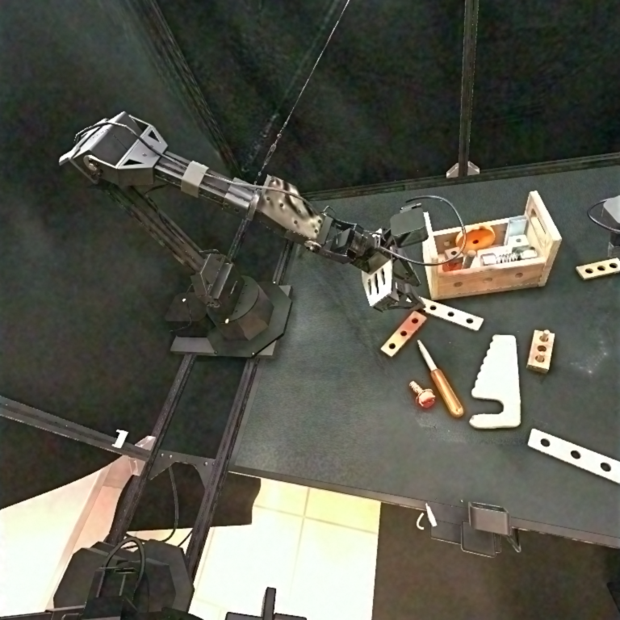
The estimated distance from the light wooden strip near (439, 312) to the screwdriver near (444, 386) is 16 centimeters.
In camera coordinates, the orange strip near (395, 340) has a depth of 68 centimeters.
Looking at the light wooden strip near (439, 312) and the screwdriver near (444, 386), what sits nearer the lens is the screwdriver.
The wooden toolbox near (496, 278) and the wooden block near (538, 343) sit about 14 centimeters from each other.
